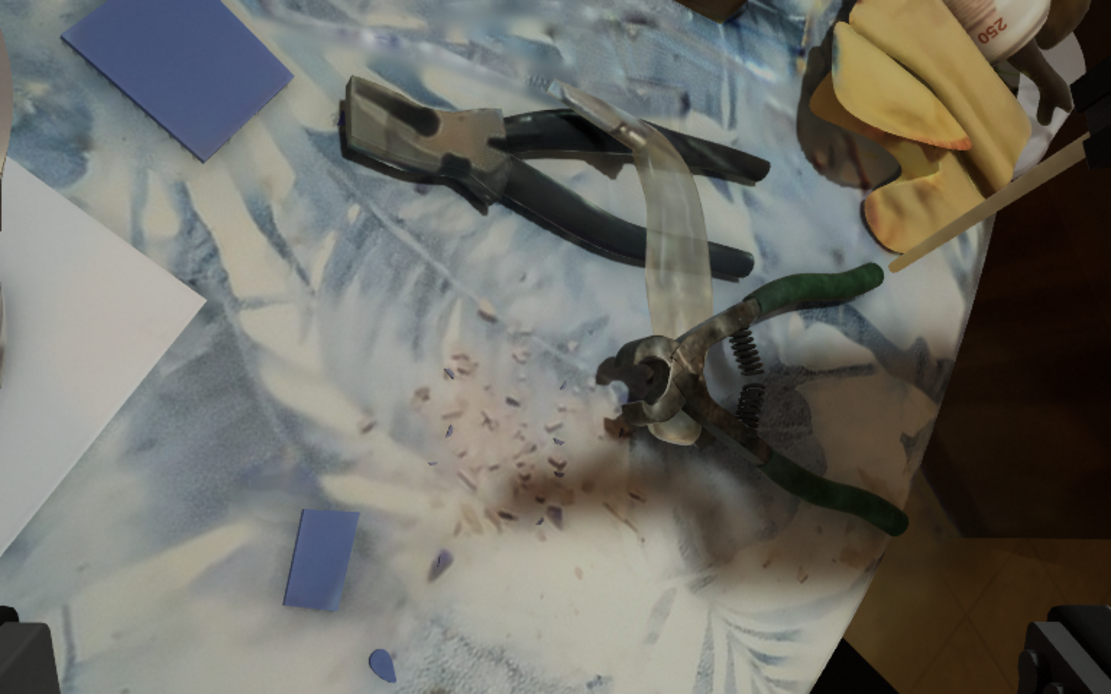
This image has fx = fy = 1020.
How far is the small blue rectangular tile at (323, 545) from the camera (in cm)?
35.7
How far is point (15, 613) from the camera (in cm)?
7.8
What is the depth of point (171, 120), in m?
0.37
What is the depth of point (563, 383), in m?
0.43
